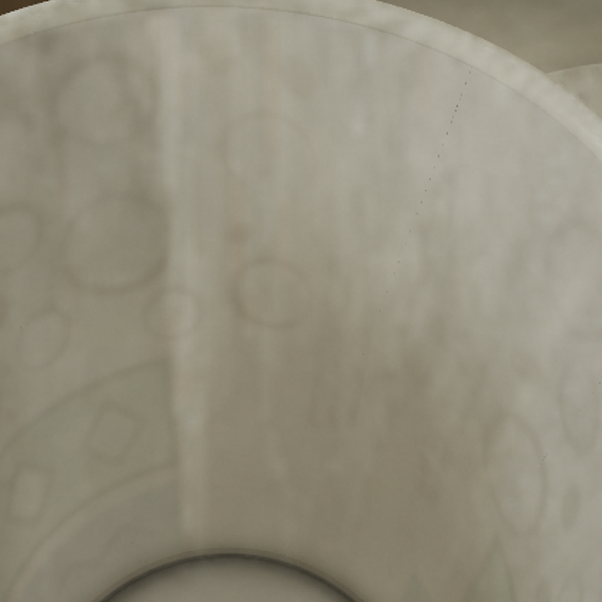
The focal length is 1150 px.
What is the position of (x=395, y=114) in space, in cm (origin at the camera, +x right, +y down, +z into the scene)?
(1.1, -2.1, 12.7)

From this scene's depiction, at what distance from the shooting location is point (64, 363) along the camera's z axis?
0.499ft

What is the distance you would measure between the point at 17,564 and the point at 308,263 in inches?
2.41

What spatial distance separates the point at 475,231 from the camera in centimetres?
13.0

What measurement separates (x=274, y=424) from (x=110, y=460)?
0.081 feet

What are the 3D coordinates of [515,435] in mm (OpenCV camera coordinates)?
(25, 16, 137)

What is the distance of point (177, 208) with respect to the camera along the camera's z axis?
143 millimetres

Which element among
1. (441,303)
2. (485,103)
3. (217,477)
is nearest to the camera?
(485,103)

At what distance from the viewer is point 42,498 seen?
164 mm

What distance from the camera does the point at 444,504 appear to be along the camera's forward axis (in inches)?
6.24

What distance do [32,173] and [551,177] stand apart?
5.8 centimetres

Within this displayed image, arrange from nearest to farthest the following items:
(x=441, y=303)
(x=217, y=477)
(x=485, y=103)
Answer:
(x=485, y=103), (x=441, y=303), (x=217, y=477)

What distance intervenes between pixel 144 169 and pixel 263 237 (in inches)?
0.73

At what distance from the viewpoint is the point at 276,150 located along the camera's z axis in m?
0.137

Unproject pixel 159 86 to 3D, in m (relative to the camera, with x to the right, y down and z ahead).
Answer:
(-0.016, -0.025, 0.130)

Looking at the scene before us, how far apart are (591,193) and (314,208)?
3.9 centimetres

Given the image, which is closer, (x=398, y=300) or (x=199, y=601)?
(x=398, y=300)

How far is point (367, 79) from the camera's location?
126 millimetres

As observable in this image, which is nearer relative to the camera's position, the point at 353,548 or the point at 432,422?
the point at 432,422

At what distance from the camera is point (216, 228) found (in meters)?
0.146

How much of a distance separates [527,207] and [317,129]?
0.027 meters

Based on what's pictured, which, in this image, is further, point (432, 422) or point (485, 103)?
point (432, 422)

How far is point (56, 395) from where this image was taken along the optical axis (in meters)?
0.155
